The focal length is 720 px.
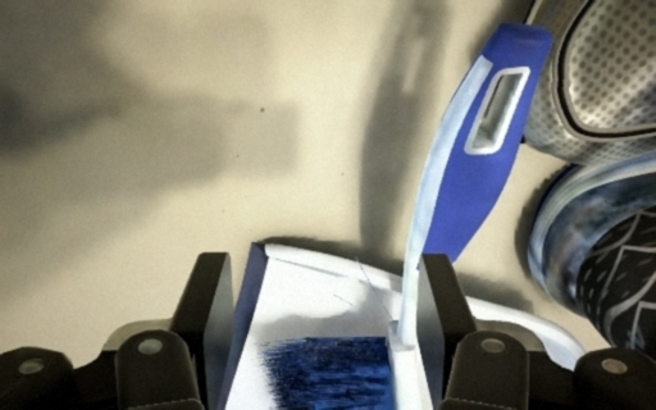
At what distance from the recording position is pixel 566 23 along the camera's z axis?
261 mm

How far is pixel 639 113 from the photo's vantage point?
10.61 inches

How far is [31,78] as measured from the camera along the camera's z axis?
0.285 metres

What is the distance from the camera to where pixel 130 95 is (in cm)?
29.4

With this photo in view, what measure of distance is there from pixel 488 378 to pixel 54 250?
0.840 ft

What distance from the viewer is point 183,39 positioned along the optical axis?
0.286m

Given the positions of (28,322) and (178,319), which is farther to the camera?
(28,322)

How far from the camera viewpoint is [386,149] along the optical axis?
320 mm

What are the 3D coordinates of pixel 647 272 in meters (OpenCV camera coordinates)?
(0.126, 0.026, 0.283)

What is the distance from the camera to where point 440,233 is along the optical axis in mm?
268

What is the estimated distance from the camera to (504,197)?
34.1cm

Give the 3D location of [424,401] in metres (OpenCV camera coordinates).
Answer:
(0.053, 0.107, 0.392)

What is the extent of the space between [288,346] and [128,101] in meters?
0.125

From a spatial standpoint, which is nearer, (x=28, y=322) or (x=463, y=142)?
(x=463, y=142)

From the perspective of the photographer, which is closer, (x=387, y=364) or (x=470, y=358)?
(x=470, y=358)

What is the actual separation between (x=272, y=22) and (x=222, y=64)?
0.087ft

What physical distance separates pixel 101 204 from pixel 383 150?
0.126m

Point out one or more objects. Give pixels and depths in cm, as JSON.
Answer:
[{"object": "blue hand brush", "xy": [360, 372], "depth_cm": 30.9}]
